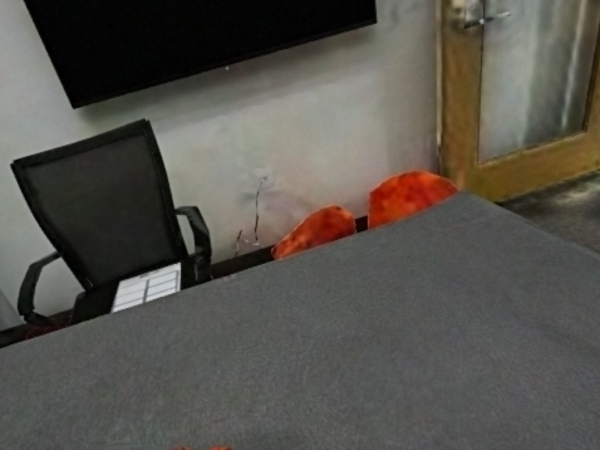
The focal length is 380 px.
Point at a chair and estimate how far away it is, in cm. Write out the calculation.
Pixel: (96, 216)
Opposite edges: (72, 143), (117, 285)
Span in pixels = √((117 − 72)² + (285 − 143)²) = 149 px
Real span ≈ 49.6 cm
Depth = focal length × real span / span in pixels = 380 × 49.6 / 149 = 126.5 cm
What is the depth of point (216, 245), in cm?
199.3
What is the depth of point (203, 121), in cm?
170.9
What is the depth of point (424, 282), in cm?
54.5
